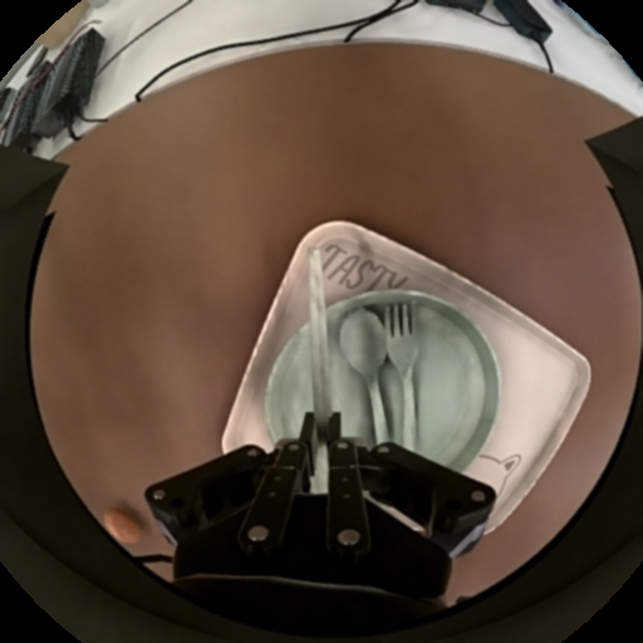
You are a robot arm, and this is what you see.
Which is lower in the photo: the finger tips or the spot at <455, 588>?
the spot at <455, 588>
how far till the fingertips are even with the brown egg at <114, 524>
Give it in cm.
about 1.7 centimeters
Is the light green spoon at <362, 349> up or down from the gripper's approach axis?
up
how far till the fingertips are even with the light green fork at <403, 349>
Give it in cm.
about 4.1 centimeters
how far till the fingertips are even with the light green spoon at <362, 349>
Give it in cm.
about 4.1 centimeters
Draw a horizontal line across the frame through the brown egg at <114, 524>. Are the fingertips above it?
yes
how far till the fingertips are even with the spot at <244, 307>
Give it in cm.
about 5.2 centimeters
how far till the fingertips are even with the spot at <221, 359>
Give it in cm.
about 5.2 centimeters
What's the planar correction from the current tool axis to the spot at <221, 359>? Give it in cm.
8.7 centimeters to the left / 2.7 centimeters up
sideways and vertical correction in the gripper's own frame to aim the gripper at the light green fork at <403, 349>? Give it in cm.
5.6 centimeters to the right / 4.0 centimeters up
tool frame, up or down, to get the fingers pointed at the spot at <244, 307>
up
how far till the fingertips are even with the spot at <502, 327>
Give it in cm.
about 4.6 centimeters
